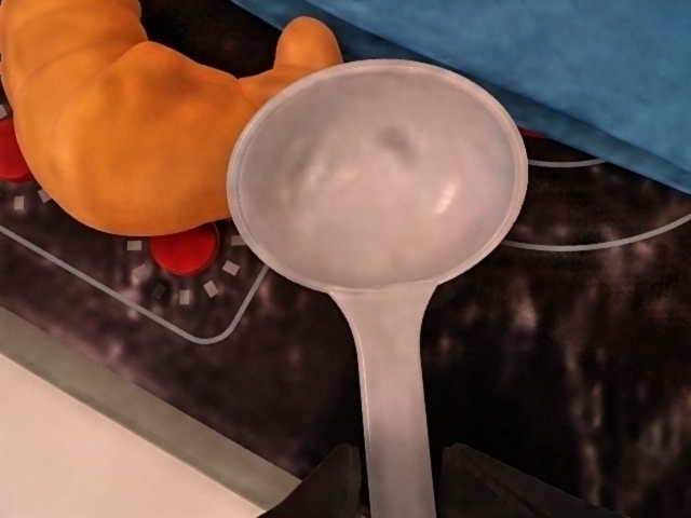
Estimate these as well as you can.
1. Need depth of the ladle at (343,155) from the camera. Roughly is fine.
11 centimetres
2. Which is further into the scene, pixel (496,313) or pixel (507,174)?
pixel (496,313)
3. What is the distance between the camera and pixel (348,90)? Roughly is fine.
10 centimetres
4. Pixel (344,127) vs pixel (260,285): is the first one farther from the camera?
nope
5. Can you estimate how far the ladle at (343,155) is from pixel (260,285)? Roughly is fine.
3 centimetres
6. Can you measure pixel (496,313) to pixel (150,44)? Roughly is fine.
7 centimetres
